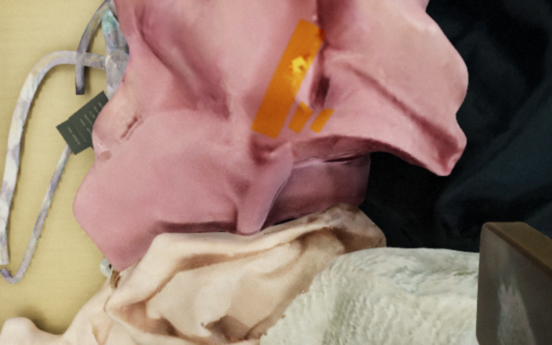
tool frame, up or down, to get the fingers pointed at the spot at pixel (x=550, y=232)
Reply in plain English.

For pointing at the spot at pixel (x=550, y=232), the required vertical shift in the gripper's own frame is down.

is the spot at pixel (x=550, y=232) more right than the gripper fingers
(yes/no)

Yes

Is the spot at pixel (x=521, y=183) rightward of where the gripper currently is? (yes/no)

Yes

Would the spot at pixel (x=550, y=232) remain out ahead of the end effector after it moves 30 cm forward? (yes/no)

No

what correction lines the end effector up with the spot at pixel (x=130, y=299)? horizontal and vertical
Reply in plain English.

The gripper is lined up with the spot at pixel (x=130, y=299) once it moves 6.3 cm left and 7.2 cm down.

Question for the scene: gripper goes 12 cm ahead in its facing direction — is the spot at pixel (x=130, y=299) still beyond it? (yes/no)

Yes

